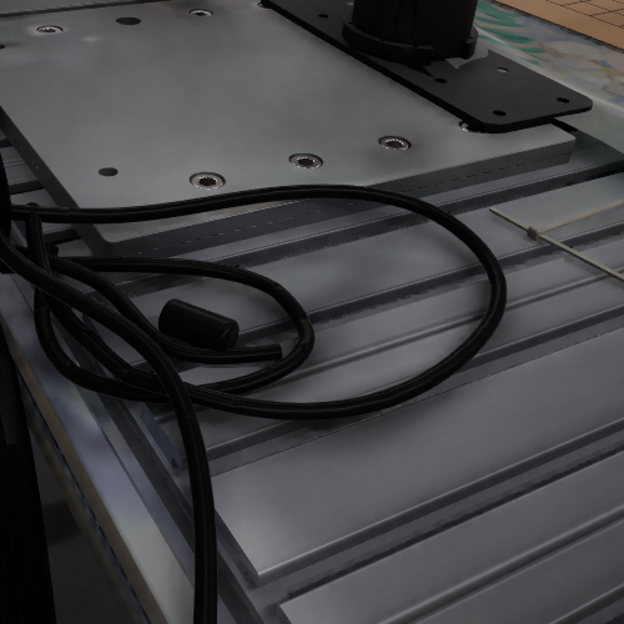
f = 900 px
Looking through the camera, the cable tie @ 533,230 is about 35.1 centimeters away.
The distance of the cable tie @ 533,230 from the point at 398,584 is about 17.5 centimeters.
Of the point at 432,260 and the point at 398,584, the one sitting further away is the point at 432,260.
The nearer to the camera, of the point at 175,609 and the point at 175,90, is the point at 175,609.
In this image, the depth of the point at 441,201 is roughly 37.1 centimeters.
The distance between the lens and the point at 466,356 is 28.2 centimeters.
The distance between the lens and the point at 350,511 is 23.3 centimeters.
